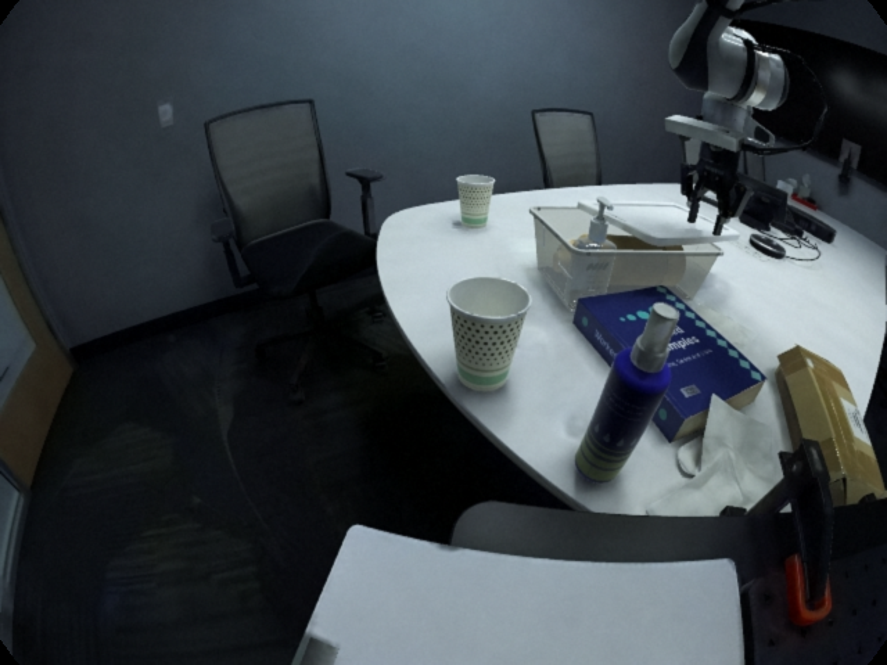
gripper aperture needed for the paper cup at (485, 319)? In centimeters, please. approximately 7.5 centimeters
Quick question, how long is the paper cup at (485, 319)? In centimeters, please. approximately 12.8 centimeters
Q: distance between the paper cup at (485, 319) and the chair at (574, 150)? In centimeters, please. approximately 166.6 centimeters
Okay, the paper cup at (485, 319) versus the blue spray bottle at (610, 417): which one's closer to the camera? the blue spray bottle
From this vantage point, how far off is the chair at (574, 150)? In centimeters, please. approximately 162.0 centimeters
